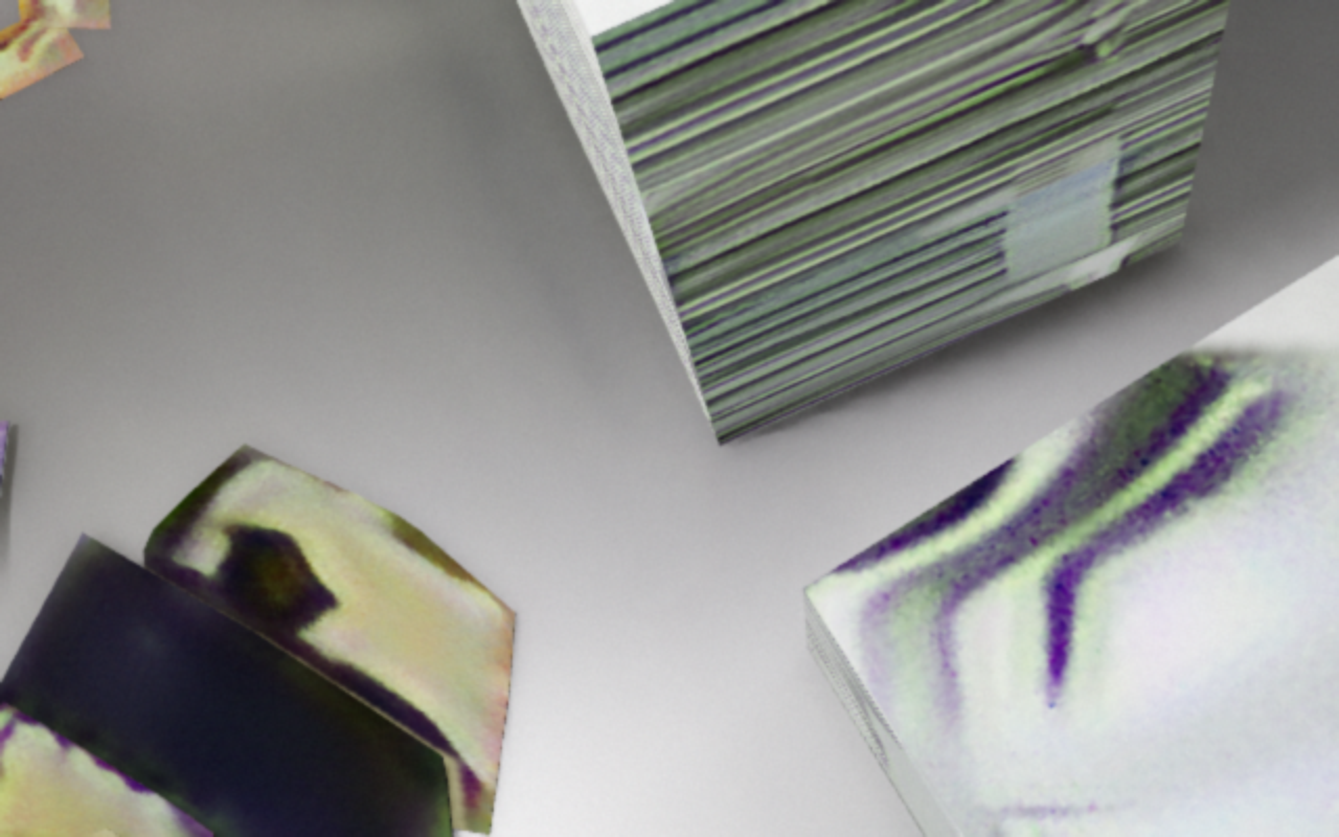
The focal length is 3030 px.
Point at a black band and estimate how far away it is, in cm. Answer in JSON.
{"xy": [243, 754], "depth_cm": 94.5}
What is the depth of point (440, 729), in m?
0.944
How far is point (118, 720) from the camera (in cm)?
95.2
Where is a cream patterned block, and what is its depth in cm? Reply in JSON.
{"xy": [419, 660], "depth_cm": 95.1}
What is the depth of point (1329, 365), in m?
0.803
